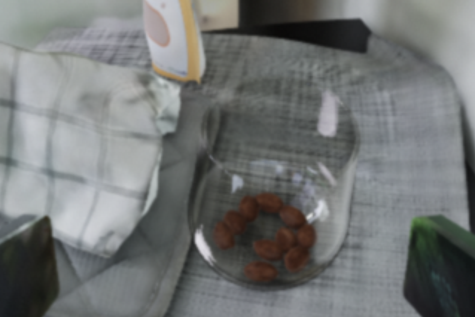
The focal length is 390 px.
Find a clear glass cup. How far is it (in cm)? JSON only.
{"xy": [265, 128], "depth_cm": 22.9}
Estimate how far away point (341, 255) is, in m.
0.242
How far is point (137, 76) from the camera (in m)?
0.248
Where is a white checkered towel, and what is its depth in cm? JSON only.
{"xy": [81, 162], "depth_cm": 22.9}
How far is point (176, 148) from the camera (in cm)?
29.5
